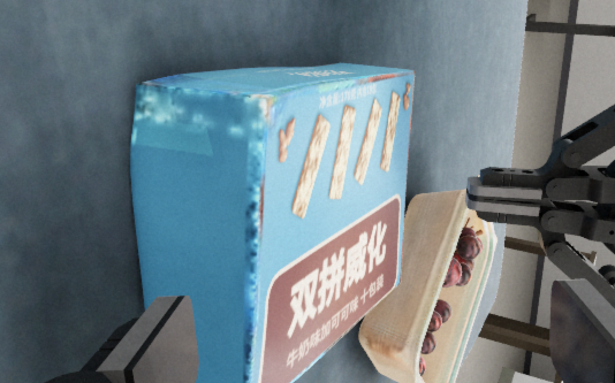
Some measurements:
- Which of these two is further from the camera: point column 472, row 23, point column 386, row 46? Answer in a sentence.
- When point column 472, row 23 and point column 386, row 46 are compared by camera distance, the farther is point column 472, row 23.
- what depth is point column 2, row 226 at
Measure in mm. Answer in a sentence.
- Point column 2, row 226 sits 200 millimetres from the camera.
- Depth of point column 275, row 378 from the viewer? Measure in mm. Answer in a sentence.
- Measured from the camera, point column 275, row 378 is 265 millimetres away.
